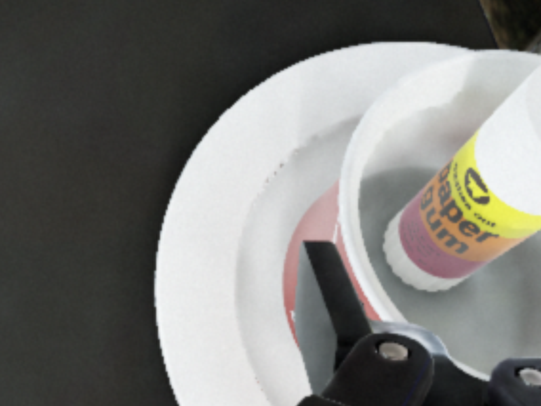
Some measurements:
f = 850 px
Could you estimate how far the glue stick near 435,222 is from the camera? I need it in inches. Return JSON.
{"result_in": 10.3}
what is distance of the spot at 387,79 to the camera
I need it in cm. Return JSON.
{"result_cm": 33.0}
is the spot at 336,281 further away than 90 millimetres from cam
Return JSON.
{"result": true}
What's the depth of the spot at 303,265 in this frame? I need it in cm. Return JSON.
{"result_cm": 17.3}
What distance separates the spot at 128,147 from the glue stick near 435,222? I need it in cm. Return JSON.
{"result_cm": 11.9}
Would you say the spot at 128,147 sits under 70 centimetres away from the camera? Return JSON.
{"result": true}
